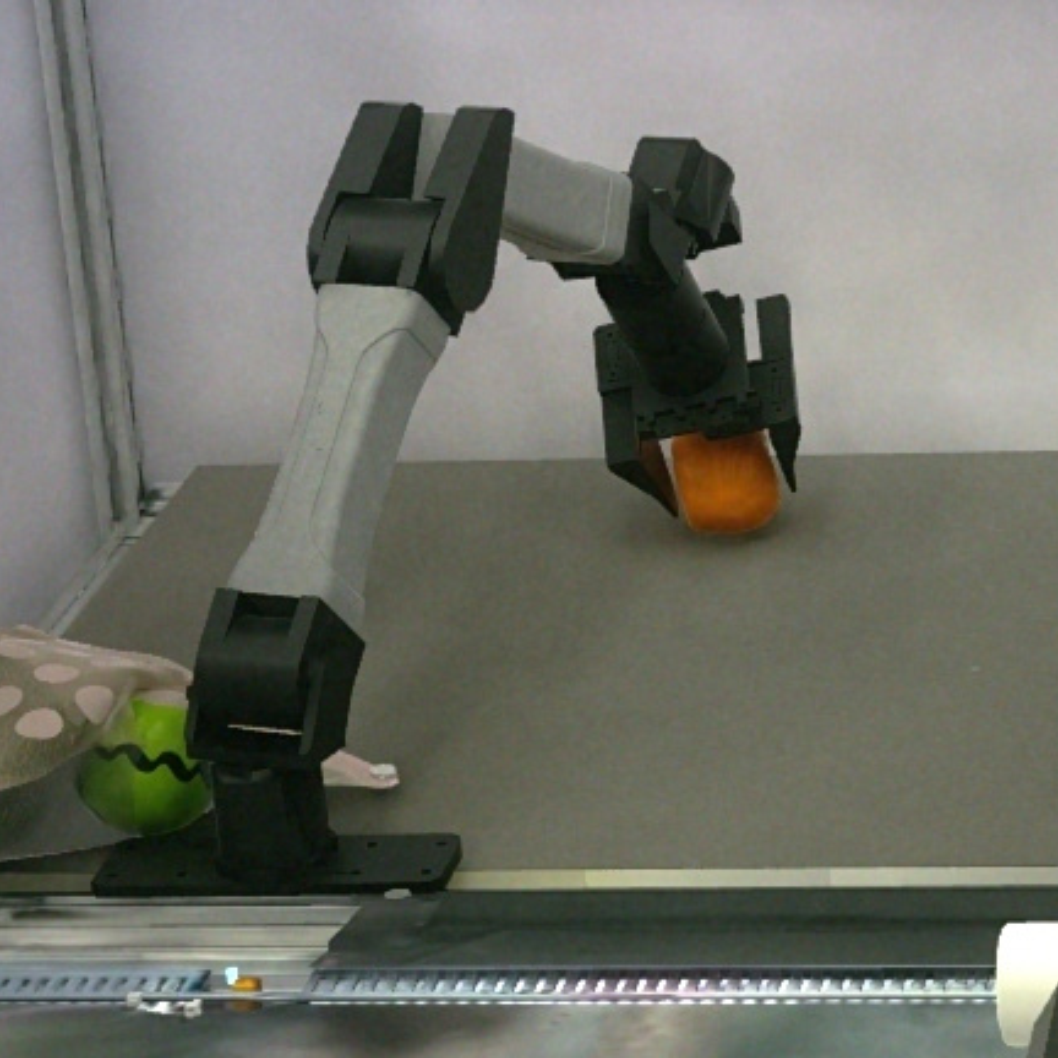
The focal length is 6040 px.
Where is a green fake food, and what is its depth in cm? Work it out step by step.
Pixel: (155, 787)
Edge pixels: (167, 705), (167, 832)
Apparent span = 832 - 705 = 127 px
Physical span ~ 7.3 cm
Depth = focal length * physical span / apparent span = 6040 * 7.3 / 127 = 347.2 cm
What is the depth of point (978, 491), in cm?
390.9
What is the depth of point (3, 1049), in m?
3.185
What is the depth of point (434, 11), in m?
3.946
